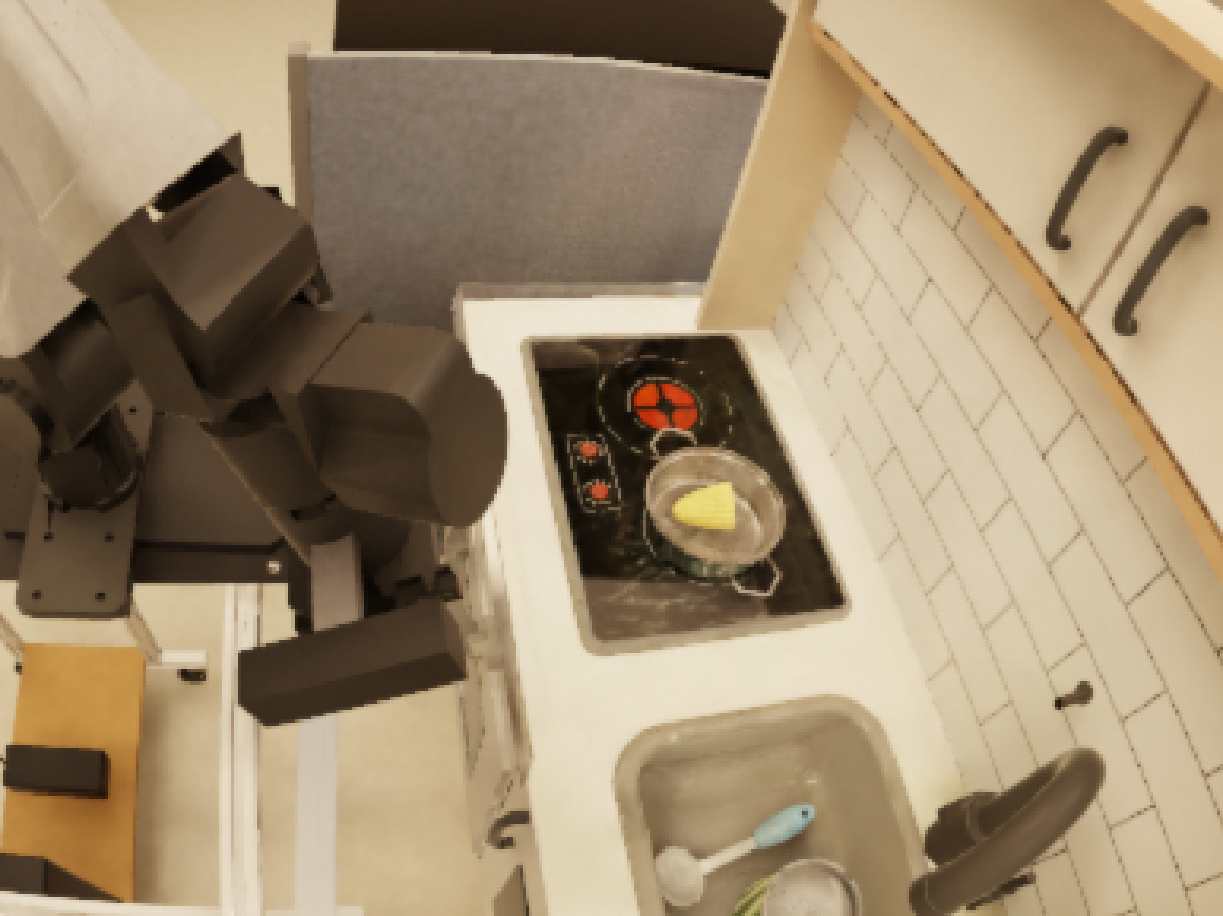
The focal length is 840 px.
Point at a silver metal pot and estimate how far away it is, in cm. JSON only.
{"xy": [768, 527], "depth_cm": 55.4}
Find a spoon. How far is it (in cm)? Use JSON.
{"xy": [682, 885], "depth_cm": 44.6}
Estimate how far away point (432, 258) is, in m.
0.86
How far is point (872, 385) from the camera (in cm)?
56.9
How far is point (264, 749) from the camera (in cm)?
104.9
